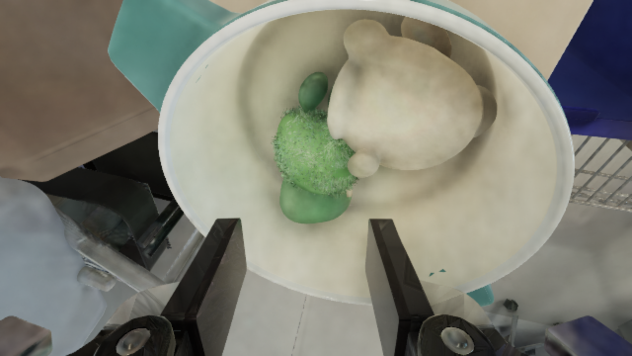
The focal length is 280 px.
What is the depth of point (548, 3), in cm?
9.6
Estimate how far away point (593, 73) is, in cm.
24.6
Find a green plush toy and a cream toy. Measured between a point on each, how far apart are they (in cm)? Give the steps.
Green plush toy: at (300, 158), depth: about 12.3 cm
Cream toy: at (384, 93), depth: about 9.8 cm
Difference across the image: about 3.7 cm
Depth difference = 12.3 - 9.8 = 2.5 cm
Total distance = sqrt(difference across the image^2 + depth difference^2) = sqrt(3.7^2 + 2.5^2) = 4.5 cm
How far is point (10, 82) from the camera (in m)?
0.248
